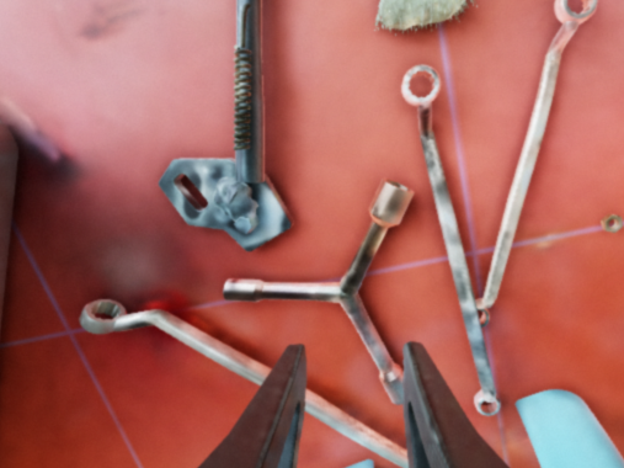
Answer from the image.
distance the silver box end wrench at x=500, y=256 to the offset wrench at x=459, y=278: 0.028m.
less depth (the silver box end wrench at x=500, y=256 vs the spot at x=58, y=108): The silver box end wrench at x=500, y=256.
farther from lens, the offset wrench at x=459, y=278 or the spot at x=3, y=187: The spot at x=3, y=187.
farther one between the spot at x=72, y=102 and the spot at x=248, y=47: The spot at x=72, y=102.
closest to lens, the spot at x=142, y=134 or the spot at x=168, y=309: The spot at x=142, y=134.
straight-line distance the spot at x=248, y=47 to the spot at x=58, y=108: 0.134m.
spatial distance the spot at x=72, y=102 to the spot at x=38, y=377: 0.219m.
measured depth of the spot at x=38, y=377: 0.299m.
